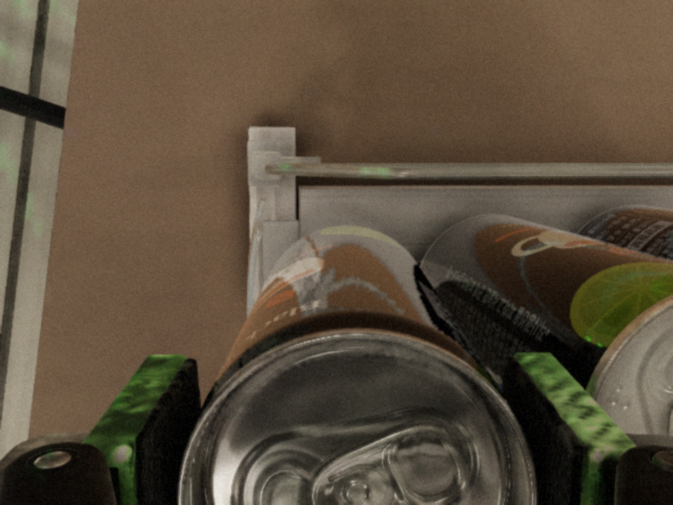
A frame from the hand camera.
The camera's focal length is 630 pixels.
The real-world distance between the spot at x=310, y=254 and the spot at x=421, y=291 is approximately 4 cm.
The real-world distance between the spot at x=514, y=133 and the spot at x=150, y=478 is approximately 19 cm.
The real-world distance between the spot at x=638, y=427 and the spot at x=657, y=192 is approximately 14 cm.
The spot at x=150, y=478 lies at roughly 9 cm from the camera.
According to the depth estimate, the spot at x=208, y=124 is 22 cm from the camera.
